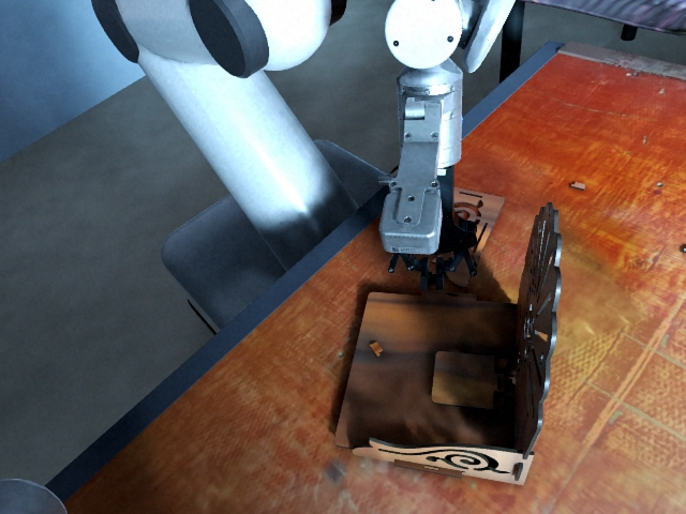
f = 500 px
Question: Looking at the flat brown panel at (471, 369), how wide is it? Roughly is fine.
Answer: Around 3 inches

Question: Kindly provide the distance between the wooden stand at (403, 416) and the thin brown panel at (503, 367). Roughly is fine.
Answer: Around 4 inches

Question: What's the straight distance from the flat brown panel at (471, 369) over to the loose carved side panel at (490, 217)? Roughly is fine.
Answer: Around 9 inches

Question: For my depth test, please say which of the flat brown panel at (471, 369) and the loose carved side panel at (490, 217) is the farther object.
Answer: The loose carved side panel

